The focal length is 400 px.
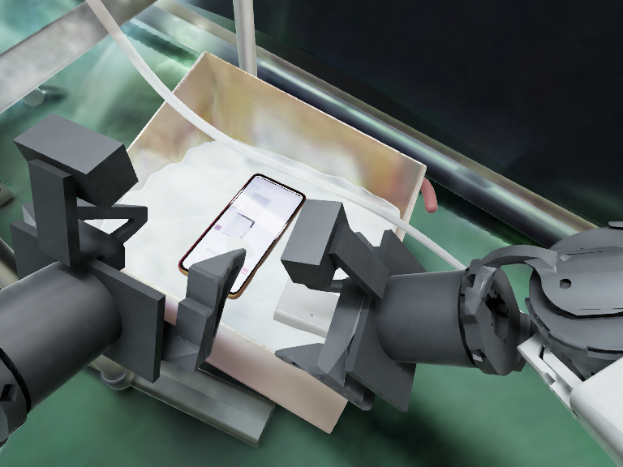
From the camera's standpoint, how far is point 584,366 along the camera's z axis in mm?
183

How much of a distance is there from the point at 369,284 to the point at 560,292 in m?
0.091

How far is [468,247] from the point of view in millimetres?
721

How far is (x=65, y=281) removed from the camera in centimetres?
20.5

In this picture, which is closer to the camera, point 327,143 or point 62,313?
point 62,313

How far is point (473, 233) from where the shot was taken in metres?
0.741

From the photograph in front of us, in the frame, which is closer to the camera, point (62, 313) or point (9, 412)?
point (9, 412)

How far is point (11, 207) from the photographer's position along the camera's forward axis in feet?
2.359

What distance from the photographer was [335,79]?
39.05 inches

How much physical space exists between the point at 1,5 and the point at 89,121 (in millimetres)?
599

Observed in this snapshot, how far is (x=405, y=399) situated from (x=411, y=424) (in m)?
0.330

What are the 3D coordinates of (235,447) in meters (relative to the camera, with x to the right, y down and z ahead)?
(-0.098, 0.275, 0.519)

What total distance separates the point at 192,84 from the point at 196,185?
129 millimetres

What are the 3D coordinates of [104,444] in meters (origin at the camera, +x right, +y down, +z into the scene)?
(-0.264, 0.269, 0.513)

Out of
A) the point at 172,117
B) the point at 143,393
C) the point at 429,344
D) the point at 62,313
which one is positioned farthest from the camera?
the point at 143,393

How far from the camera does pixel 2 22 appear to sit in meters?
1.061

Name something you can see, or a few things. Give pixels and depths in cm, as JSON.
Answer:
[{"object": "white cable", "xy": [122, 40], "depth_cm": 27.6}]

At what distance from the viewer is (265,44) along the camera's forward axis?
106.7 centimetres
